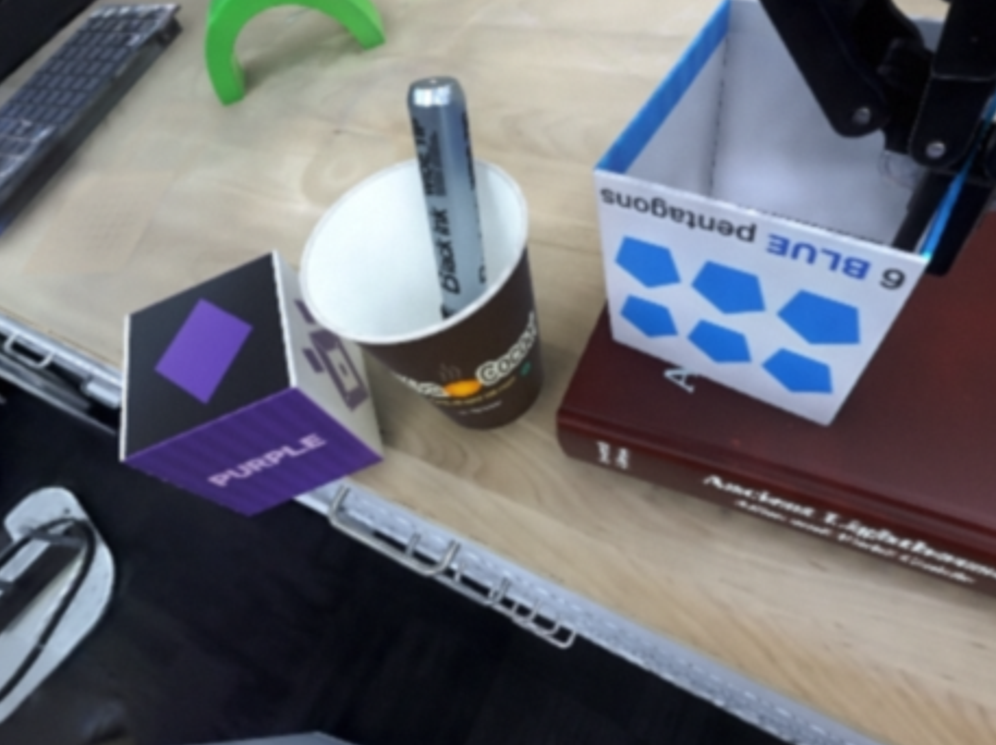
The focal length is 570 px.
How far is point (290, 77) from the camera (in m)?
0.489
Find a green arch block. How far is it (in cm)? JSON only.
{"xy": [229, 5], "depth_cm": 43.1}
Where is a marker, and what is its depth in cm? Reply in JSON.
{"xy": [445, 188], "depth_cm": 21.3}
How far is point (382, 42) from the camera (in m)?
0.477
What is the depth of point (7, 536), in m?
1.483
